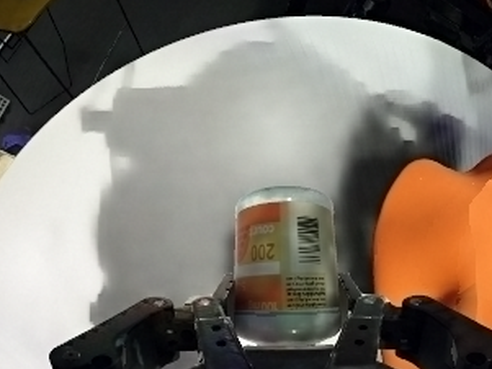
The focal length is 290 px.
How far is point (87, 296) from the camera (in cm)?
15.0
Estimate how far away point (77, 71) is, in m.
1.221
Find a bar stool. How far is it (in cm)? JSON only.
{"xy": [7, 8], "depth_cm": 50.9}
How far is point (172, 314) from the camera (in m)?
0.098
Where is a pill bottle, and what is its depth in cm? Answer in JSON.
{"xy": [308, 301], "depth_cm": 11.7}
